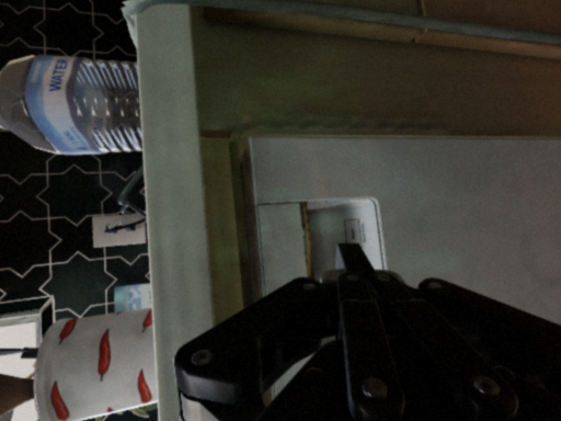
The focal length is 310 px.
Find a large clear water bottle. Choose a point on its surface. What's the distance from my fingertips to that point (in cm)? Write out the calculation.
Where the fingertips would meet: pixel (347, 260), depth ~ 17.0 cm
Large clear water bottle: pixel (52, 107), depth ~ 45.6 cm
Forward = object depth - fingertip depth = 45.6 - 17.0 = 28.6 cm
Right of the fingertips ~ -39.2 cm
Down from the fingertips ~ -18.5 cm
Total distance = sqrt(forward**2 + right**2 + down**2) = sqrt(28.6**2 + (-39.2)**2 + (-18.5)**2) = 51.9 cm
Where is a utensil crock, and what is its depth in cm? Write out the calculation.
Pixel: (81, 360)
Edge pixels: (88, 316), (100, 416)
Size in the image = sqrt((100 - 88)**2 + (416 - 316)**2) = 101 px
Real size ~ 13.0 cm
Depth = focal length * real size / size in the image = 310 * 13.0 / 101 = 39.9 cm
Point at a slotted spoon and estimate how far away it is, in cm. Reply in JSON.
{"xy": [9, 390], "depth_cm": 36.9}
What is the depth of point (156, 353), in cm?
19.4
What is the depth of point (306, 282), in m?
0.120
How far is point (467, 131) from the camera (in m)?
0.322
